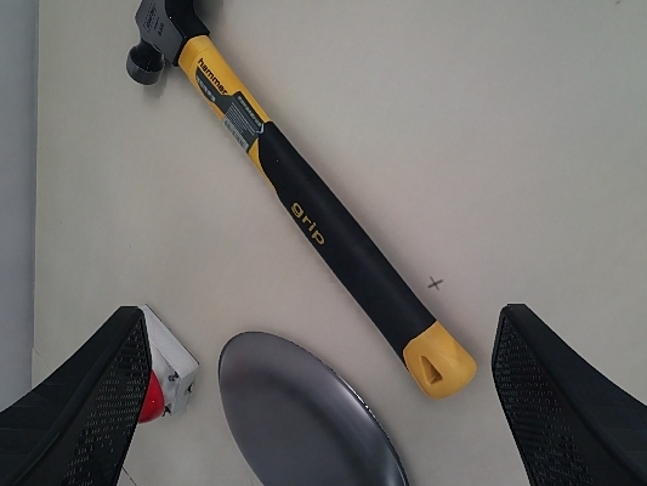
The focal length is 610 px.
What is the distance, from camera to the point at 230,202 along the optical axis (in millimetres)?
411

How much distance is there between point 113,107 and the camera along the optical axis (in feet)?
1.511

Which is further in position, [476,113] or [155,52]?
[155,52]

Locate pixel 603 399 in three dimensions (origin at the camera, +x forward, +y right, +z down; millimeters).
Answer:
(118, 54, 30)

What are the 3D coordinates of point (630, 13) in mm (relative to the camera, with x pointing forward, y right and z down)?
(209, 105, -78)

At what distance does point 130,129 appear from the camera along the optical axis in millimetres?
457

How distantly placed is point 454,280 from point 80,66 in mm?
339

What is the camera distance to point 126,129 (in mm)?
461

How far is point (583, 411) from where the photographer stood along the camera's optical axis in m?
0.114

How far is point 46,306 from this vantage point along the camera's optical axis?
0.778 m

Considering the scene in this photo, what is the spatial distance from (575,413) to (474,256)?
0.602 ft

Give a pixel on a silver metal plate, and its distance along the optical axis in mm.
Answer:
(302,418), 426 mm

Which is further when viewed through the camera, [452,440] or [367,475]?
[367,475]

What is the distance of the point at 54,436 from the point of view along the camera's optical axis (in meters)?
0.105

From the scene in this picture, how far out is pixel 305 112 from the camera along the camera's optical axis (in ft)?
1.080

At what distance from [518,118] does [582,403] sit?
0.161 meters

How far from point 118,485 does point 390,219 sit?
771 mm

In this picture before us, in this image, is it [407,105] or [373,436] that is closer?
[407,105]
